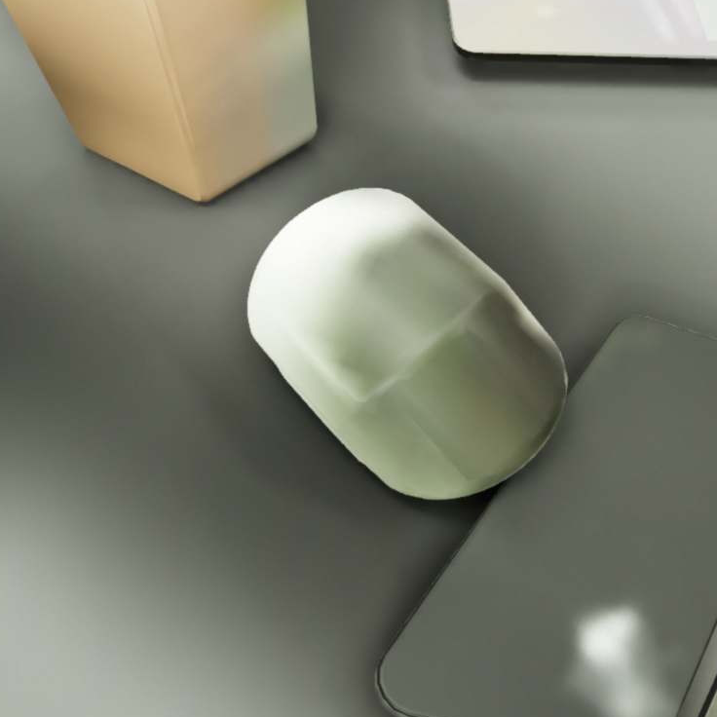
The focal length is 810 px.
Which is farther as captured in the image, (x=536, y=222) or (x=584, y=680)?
(x=536, y=222)

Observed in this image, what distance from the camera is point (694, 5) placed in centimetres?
29.7

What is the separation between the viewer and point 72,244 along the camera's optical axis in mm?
249

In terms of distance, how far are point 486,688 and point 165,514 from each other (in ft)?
0.296

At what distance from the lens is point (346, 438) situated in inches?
7.83

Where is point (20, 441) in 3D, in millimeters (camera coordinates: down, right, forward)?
(23, -93, 216)

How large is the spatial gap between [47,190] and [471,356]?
156 mm

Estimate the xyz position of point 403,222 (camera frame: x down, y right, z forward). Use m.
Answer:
(-0.034, 0.011, 0.202)

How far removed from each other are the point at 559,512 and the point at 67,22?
0.602 ft

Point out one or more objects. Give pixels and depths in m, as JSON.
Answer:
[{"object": "peach-orange block", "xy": [178, 33], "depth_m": 0.205}, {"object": "dark grey phone", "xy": [567, 543], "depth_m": 0.198}, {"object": "white mouse", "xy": [318, 304], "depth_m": 0.194}]

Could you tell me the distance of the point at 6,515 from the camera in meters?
0.206

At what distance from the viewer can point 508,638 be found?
0.611 feet

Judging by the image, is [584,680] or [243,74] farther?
[243,74]

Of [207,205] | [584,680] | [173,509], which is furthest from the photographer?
[207,205]

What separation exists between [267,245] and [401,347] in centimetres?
8.6

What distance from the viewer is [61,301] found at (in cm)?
23.8

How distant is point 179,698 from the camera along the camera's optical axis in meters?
0.188

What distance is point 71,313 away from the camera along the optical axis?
23.7 centimetres
